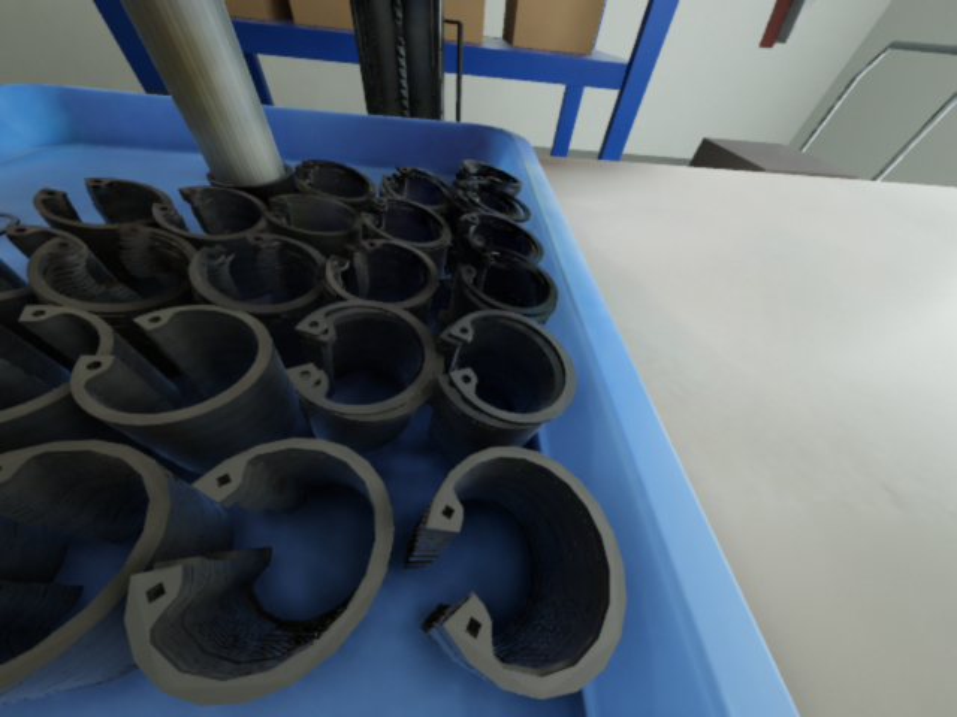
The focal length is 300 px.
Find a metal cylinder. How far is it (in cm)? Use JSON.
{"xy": [183, 47], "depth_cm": 10.1}
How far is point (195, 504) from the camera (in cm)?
6.3
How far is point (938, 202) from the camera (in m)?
0.320
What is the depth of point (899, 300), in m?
0.183
